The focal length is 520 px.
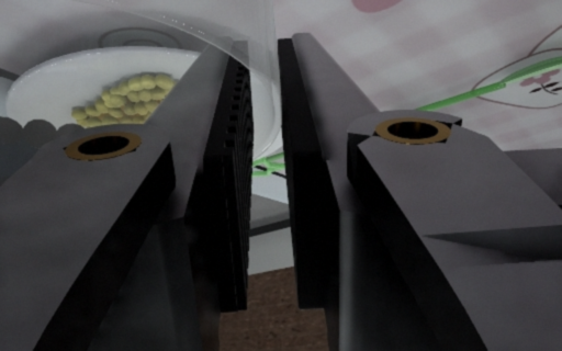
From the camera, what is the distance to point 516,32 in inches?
9.93

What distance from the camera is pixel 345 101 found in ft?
0.213

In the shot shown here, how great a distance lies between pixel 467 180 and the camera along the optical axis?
0.110ft

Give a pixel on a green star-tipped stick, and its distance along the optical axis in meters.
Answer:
(544, 66), 0.264 meters

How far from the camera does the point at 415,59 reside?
0.271 m

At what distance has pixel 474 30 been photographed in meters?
0.249

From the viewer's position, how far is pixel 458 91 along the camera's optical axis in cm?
30.7

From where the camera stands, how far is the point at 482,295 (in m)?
0.023

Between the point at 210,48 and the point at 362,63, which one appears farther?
the point at 362,63

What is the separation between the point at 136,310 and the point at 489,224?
0.094 ft

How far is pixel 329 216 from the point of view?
4.8 cm

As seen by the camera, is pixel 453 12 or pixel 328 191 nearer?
pixel 328 191

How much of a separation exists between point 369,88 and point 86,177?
27.3cm

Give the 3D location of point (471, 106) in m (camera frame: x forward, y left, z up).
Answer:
(0.327, -0.120, 0.043)

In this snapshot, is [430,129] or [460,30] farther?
[460,30]

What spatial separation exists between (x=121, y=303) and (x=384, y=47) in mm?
237

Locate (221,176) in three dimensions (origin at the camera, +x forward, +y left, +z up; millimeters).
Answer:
(53, 6, 0)

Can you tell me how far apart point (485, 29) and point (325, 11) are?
0.081 m
